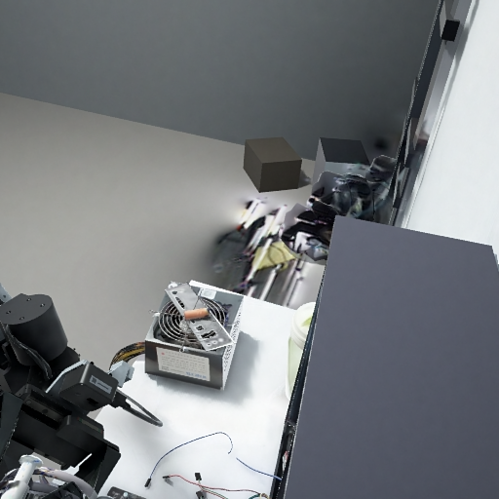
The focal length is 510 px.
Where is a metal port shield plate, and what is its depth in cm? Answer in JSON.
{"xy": [184, 290], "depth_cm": 95.1}
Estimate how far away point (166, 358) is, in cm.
87.3
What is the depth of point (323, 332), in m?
0.440
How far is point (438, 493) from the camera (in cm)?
33.3
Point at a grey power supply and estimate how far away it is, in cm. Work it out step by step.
Location: (190, 363)
Edge pixels: (148, 331), (232, 354)
Apparent size = sqrt((232 - 148)^2 + (354 - 331)^2) = 87 px
Real size: about 16.0 cm
Distance = focal length * real size / apparent size = 510 * 16.0 / 87 = 93.8 cm
